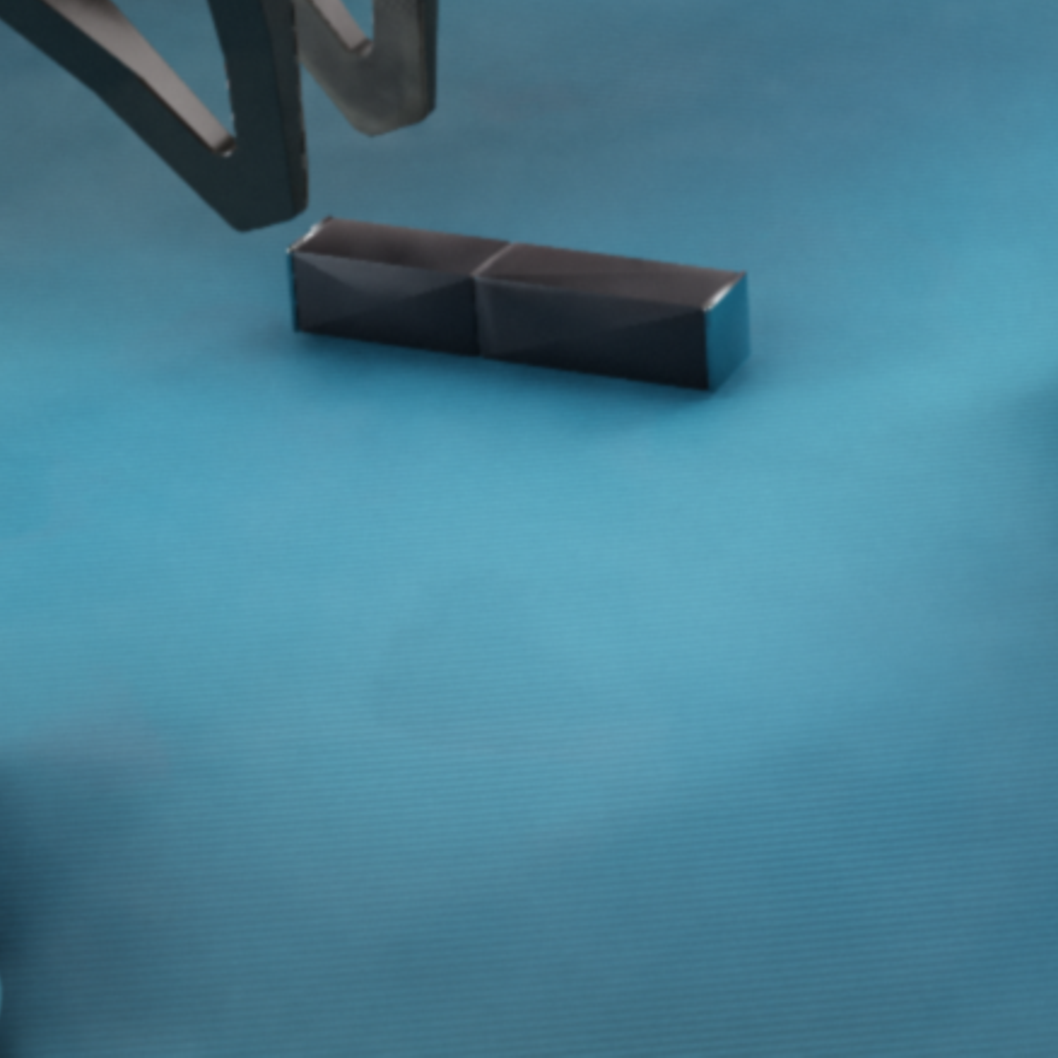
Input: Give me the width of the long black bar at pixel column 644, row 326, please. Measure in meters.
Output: 0.021 m
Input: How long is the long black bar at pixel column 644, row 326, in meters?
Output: 0.045 m
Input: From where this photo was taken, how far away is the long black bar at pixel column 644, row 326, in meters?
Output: 0.792 m
